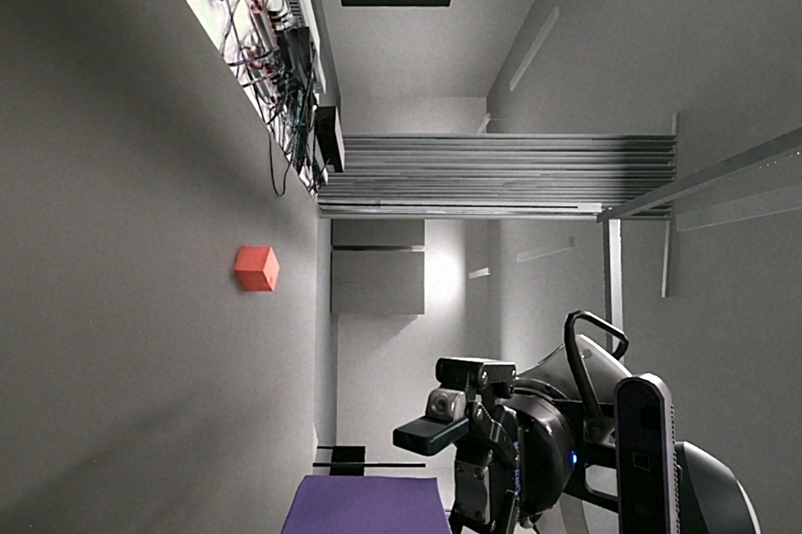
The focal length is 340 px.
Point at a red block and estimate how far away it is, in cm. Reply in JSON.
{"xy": [252, 274], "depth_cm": 60.1}
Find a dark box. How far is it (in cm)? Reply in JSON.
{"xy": [329, 134], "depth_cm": 112.0}
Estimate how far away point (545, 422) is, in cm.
22.7
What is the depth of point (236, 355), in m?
0.607
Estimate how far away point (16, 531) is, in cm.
24.3
